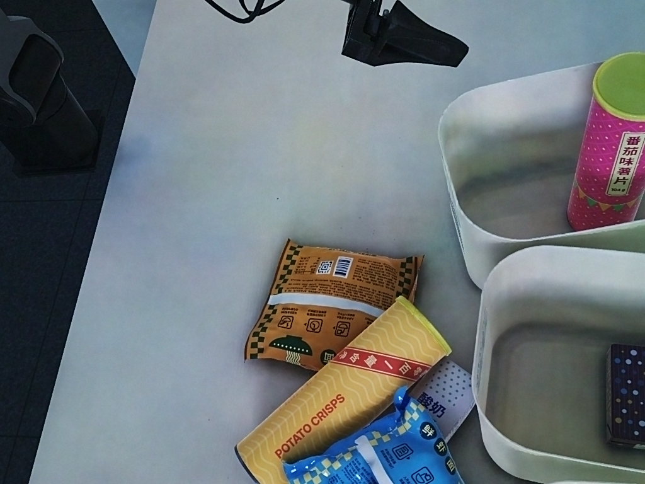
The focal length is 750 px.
What is the distance between the camera and point <197, 89>?
roughly 0.98 m
Could you estimate how far point <125, 162> is from the camera?
roughly 0.94 m
Looking at this photo, what's the depth of point <410, 130>?
roughly 0.90 m
Need to know the nearer one: point <432, 384> or point <227, 24>.
point <432, 384>
Depth reading at point <58, 193>?
roughly 1.91 m
i need the depth for point <102, 144>
roughly 1.97 m
